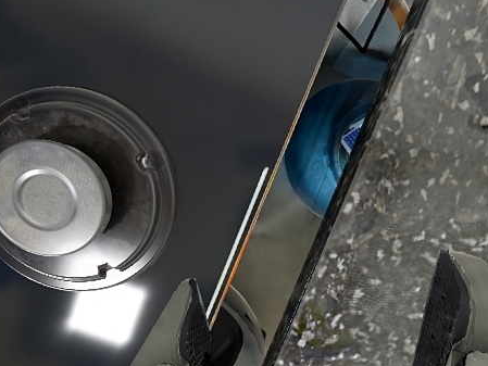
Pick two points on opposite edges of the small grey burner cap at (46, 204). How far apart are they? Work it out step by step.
True size ≈ 7.5 cm
Opposite edges: (46, 140), (46, 256)
Size in pixels = 256 − 140 = 116 px
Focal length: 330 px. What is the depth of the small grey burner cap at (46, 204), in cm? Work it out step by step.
Depth = focal length × true size / size in pixels = 330 × 7.5 / 116 = 21.3 cm
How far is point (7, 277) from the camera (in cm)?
25.0
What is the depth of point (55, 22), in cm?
21.7
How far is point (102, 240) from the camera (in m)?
0.235
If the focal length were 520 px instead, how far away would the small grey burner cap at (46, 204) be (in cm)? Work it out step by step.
Depth = focal length × true size / size in pixels = 520 × 7.5 / 116 = 33.6 cm
